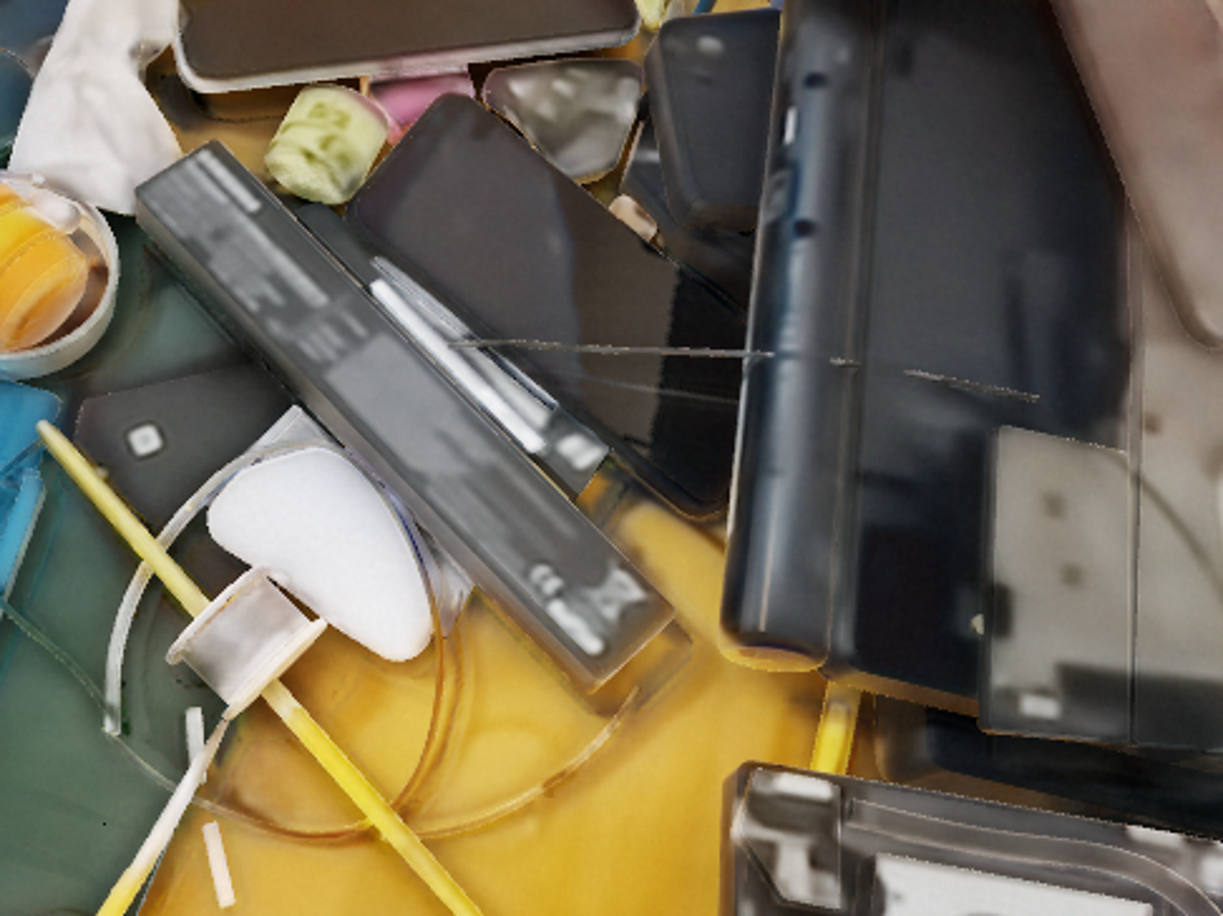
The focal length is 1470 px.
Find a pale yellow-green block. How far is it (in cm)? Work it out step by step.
Pixel: (323, 124)
Edges: (298, 196), (355, 90)
Size in pixels = sqrt((355 - 298)^2 + (196 - 90)^2) = 120 px
True size ≈ 3.9 cm
Distance from the camera = focal length * true size / size in pixels = 1470 * 3.9 / 120 = 47.8 cm
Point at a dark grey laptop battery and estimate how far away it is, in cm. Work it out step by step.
Pixel: (507, 459)
Edges: (192, 151), (656, 633)
Size in pixels = sqrt((656 - 192)^2 + (633 - 151)^2) = 669 px
True size ≈ 20.2 cm
Distance from the camera = focal length * true size / size in pixels = 1470 * 20.2 / 669 = 44.4 cm
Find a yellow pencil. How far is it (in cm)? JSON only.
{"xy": [300, 718], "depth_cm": 42.1}
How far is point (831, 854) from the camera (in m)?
0.379
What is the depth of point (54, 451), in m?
0.425
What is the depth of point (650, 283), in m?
0.488
